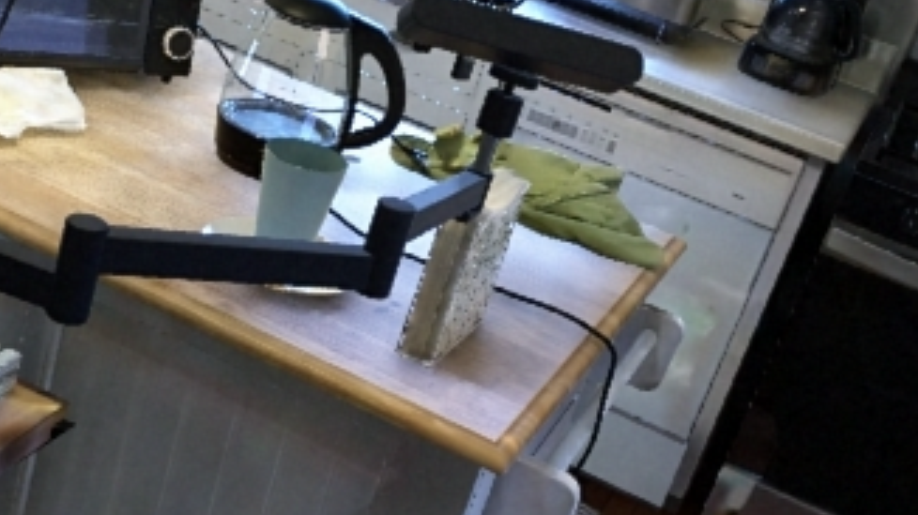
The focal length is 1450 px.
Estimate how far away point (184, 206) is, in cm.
162.0
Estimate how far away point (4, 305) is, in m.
1.558
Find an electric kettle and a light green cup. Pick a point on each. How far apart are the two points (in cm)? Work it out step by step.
Electric kettle: pixel (283, 60), depth ≈ 169.0 cm
Light green cup: pixel (299, 192), depth ≈ 146.0 cm
Offset across the image ≈ 16.8 cm
Depth offset = 169.0 − 146.0 = 23.0 cm
Total distance = √(offset across the image² + depth offset²) = √(16.8² + 23.0²) = 28.5 cm
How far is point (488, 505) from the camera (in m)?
1.477
